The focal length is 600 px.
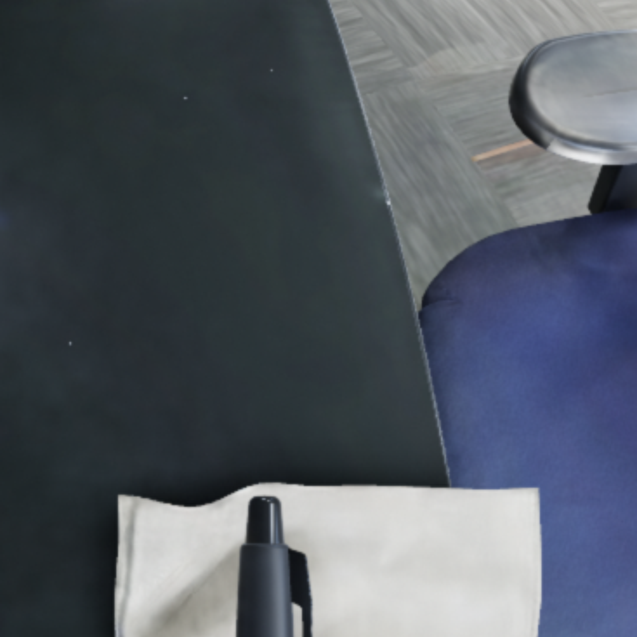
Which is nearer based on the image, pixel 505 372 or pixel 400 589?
pixel 400 589

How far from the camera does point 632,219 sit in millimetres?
471

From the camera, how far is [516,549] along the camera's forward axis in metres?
0.137

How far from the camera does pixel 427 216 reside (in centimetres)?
100.3

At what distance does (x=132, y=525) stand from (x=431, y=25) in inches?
50.54

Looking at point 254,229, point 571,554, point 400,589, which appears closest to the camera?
point 400,589

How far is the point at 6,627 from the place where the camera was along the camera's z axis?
0.417 feet

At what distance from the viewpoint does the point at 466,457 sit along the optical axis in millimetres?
390

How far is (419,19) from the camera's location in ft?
3.875

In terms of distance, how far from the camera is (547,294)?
435mm

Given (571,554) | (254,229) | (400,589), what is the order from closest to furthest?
1. (400,589)
2. (254,229)
3. (571,554)

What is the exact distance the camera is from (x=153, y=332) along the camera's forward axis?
157 millimetres

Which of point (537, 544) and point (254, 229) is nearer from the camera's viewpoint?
point (537, 544)

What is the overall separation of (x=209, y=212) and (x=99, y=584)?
10.6 cm

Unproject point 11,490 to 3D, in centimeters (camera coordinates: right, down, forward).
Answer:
(-8.2, 4.3, 14.0)

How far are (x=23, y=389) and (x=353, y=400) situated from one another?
89 millimetres

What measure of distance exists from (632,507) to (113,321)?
382 millimetres

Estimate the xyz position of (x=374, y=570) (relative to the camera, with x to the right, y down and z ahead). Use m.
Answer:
(0.014, 0.059, 0.134)

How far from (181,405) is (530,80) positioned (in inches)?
11.18

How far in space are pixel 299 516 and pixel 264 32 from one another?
16.2cm

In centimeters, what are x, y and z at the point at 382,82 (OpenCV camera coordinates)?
(12.6, -45.9, 110.6)

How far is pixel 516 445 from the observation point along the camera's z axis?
0.392 m
